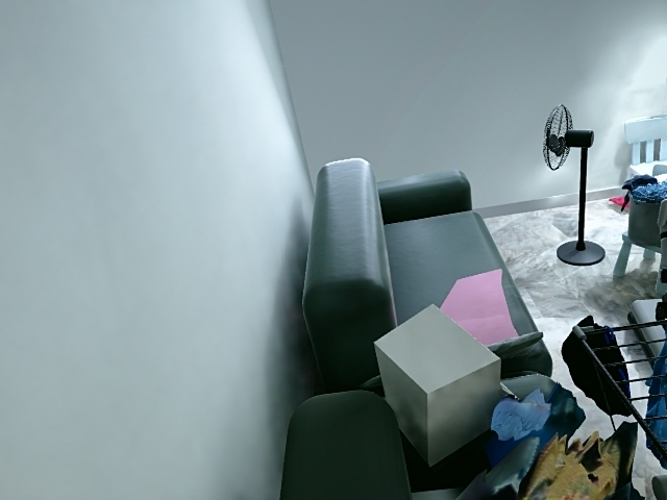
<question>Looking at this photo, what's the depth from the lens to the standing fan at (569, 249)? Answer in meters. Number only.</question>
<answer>3.70</answer>
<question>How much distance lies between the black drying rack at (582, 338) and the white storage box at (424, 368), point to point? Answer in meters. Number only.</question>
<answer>0.58</answer>
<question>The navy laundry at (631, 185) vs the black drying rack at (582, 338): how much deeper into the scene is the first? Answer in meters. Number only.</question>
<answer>1.28</answer>
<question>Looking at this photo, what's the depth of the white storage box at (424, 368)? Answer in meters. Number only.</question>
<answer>1.68</answer>
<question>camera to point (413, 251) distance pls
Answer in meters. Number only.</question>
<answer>3.26</answer>
